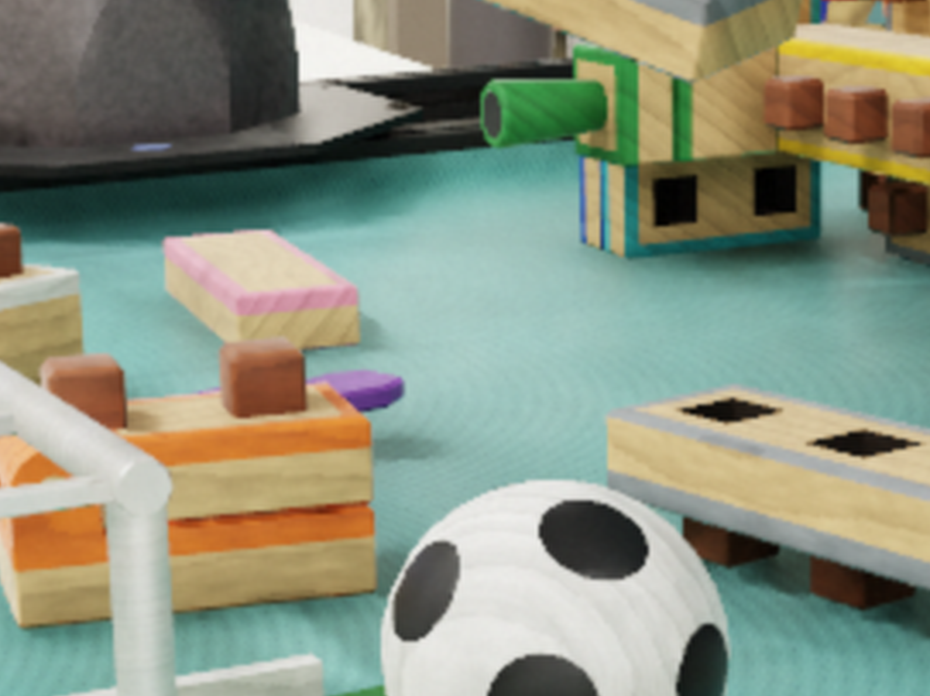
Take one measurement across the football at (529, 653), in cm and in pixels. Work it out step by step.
Actual span ~ 4.3 cm
Endpoints: (380, 653), (730, 653)
Span in the image = 730 - 380 = 350 px
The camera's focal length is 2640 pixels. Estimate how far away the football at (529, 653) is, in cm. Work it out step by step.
Depth = focal length * actual span / span in the image = 2640 * 4.3 / 350 = 32.4 cm
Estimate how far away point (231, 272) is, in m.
0.688
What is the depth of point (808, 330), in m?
0.656
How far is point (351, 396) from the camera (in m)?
0.549
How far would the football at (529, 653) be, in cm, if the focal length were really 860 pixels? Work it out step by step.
Depth = focal length * actual span / span in the image = 860 * 4.3 / 350 = 10.6 cm
